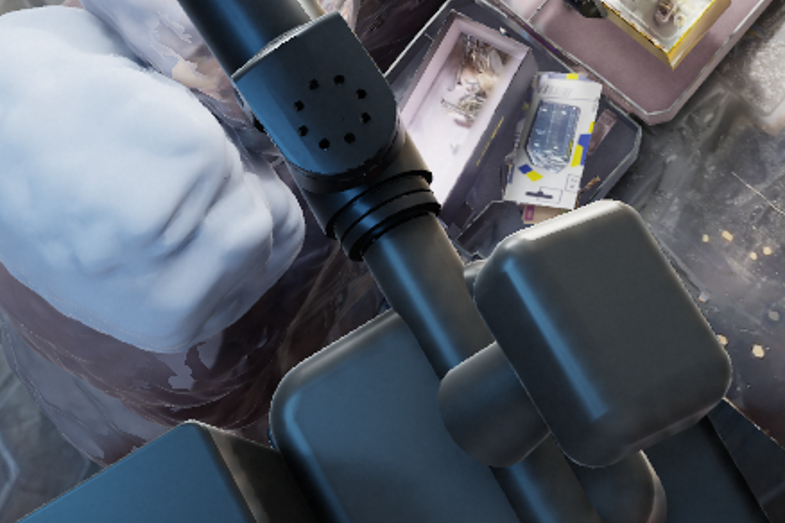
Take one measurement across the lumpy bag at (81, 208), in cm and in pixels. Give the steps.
True span ≈ 24.0 cm
Edge pixels: (18, 281), (187, 88)
Span in pixels = √((187 − 18)² + (281 − 88)²) = 257 px
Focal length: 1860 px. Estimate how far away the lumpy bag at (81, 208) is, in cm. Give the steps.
Depth = focal length × true span ÷ span in pixels = 1860 × 24.0 ÷ 257 = 173.7 cm
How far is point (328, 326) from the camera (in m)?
2.135
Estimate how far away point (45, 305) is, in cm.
191.6
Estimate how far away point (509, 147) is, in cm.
182.9
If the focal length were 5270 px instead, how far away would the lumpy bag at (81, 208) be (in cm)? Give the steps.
Depth = focal length × true span ÷ span in pixels = 5270 × 24.0 ÷ 257 = 492.1 cm
